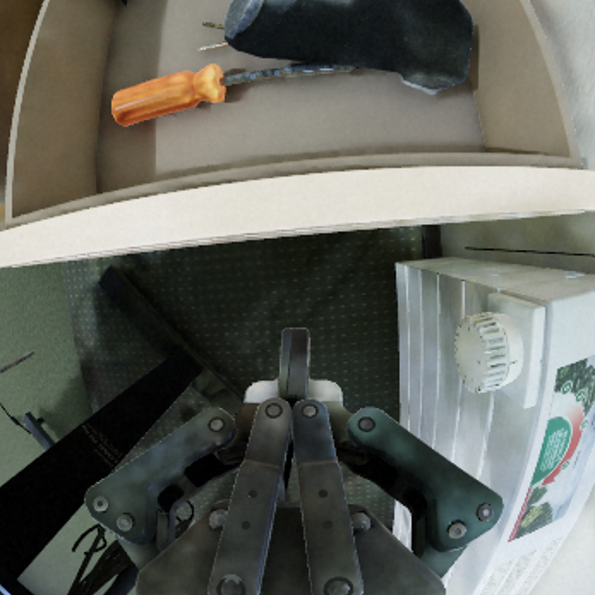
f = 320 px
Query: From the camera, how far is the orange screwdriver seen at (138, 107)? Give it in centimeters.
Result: 18.0 cm
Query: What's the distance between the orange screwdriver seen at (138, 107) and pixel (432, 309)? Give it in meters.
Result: 0.407 m
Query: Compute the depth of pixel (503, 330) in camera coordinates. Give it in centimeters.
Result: 19.0 cm
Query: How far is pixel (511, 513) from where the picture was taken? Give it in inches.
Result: 7.7 in
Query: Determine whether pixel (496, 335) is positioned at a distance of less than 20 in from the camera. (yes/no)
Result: Yes
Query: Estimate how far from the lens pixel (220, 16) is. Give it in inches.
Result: 7.4 in
